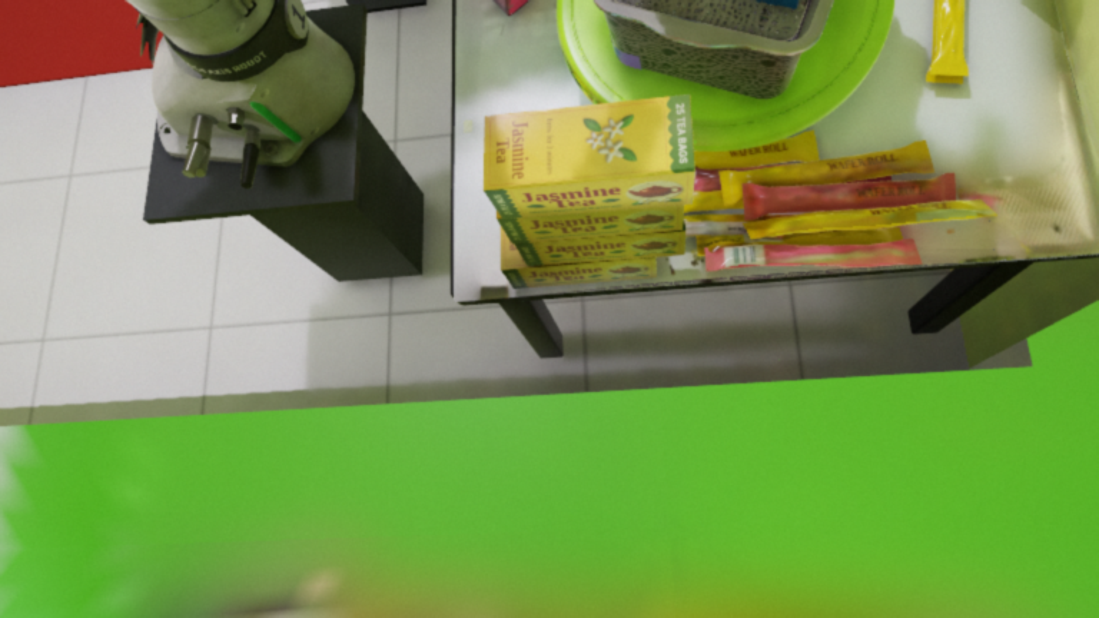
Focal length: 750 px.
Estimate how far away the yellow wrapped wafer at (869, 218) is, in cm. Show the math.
Physical size ≈ 20.8 cm
Edge pixels: (745, 229), (990, 208)
Size in pixels = √((990 - 745)² + (229 - 208)²) = 246 px
Depth = focal length · physical size / size in pixels = 750 · 20.8 / 246 = 63.4 cm
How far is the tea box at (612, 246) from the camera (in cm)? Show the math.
Physical size ≈ 14.0 cm
Edge pixels: (524, 259), (685, 237)
Size in pixels = √((685 - 524)² + (259 - 237)²) = 162 px
Depth = focal length · physical size / size in pixels = 750 · 14.0 / 162 = 64.8 cm
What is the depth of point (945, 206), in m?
0.649
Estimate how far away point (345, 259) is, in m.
1.076
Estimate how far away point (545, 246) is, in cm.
62.4
